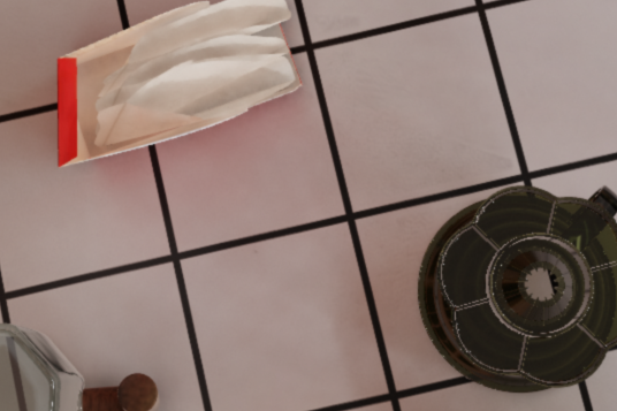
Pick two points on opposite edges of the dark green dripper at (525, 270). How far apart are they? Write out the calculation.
Actual span: about 10.0 cm
Edge pixels: (511, 186), (545, 389)
Span in pixels = sqrt((545 - 511)^2 + (389 - 186)^2) = 206 px
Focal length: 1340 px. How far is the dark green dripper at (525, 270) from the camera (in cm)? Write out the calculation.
Distance = focal length * actual span / span in pixels = 1340 * 10.0 / 206 = 65.0 cm
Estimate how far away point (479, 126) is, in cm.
75.0
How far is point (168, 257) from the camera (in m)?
0.748
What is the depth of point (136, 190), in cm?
75.7
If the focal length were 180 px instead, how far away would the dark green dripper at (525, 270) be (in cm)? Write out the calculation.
Distance = focal length * actual span / span in pixels = 180 * 10.0 / 206 = 8.7 cm
